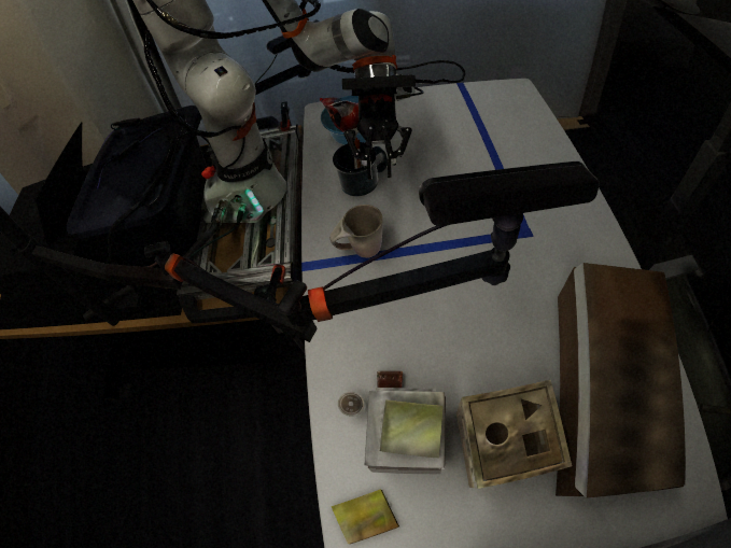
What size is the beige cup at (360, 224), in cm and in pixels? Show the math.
Actual size ~ 9.9 cm
Endpoints: (352, 249), (368, 204)
Apparent size = sqrt((368 - 352)**2 + (249 - 204)**2) = 48 px
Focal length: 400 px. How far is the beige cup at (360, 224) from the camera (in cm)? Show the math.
Depth = focal length * actual size / apparent size = 400 * 9.9 / 48 = 82.5 cm
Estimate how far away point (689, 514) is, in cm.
49.9
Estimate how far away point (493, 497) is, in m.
0.578
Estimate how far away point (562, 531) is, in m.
0.528
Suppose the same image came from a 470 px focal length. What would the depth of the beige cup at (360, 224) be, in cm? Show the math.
Depth = focal length * actual size / apparent size = 470 * 9.9 / 48 = 96.9 cm
